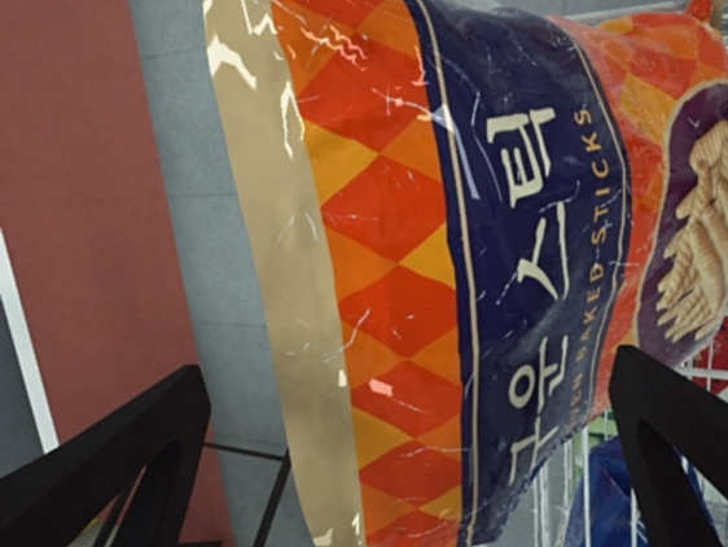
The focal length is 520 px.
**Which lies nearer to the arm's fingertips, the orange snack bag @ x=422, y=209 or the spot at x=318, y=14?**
orange snack bag @ x=422, y=209

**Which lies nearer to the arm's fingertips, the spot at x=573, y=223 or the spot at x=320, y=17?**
spot at x=573, y=223

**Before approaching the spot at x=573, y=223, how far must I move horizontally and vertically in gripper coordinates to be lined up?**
right: 3.8 cm, up: 2.5 cm

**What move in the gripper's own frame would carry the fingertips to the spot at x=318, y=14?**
left: 1.7 cm, up: 7.0 cm, forward: 2.5 cm

